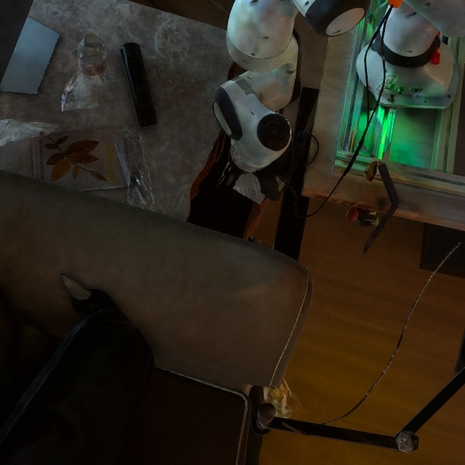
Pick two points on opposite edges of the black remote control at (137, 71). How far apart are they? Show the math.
Actual span ~ 4.7 cm
Endpoints: (126, 74), (145, 69)
Apparent span = sqrt((145 - 126)**2 + (74 - 69)**2) = 20 px
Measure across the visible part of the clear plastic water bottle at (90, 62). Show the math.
Actual span ~ 6.3 cm
Endpoints: (78, 63), (107, 61)
Apparent span = sqrt((107 - 78)**2 + (63 - 61)**2) = 29 px
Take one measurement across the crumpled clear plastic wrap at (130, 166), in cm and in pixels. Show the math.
Actual span ~ 6.4 cm
Endpoints: (118, 168), (145, 164)
Apparent span = sqrt((145 - 118)**2 + (168 - 164)**2) = 27 px
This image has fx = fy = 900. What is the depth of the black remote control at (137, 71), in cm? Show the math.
Distance from the camera = focal length * actual span / apparent span = 900 * 4.7 / 20 = 211.5 cm
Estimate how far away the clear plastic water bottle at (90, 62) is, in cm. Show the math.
Distance from the camera = focal length * actual span / apparent span = 900 * 6.3 / 29 = 195.5 cm
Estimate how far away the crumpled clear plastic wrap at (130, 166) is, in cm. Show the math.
Distance from the camera = focal length * actual span / apparent span = 900 * 6.4 / 27 = 213.3 cm
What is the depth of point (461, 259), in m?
2.472
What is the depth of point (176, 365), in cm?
199.4
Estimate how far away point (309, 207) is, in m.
2.661
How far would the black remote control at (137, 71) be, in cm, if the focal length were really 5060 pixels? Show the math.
Distance from the camera = focal length * actual span / apparent span = 5060 * 4.7 / 20 = 1189.1 cm
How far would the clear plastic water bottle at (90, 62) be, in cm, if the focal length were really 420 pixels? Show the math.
Distance from the camera = focal length * actual span / apparent span = 420 * 6.3 / 29 = 91.2 cm
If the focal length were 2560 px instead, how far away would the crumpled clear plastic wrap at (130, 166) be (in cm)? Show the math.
Distance from the camera = focal length * actual span / apparent span = 2560 * 6.4 / 27 = 606.8 cm
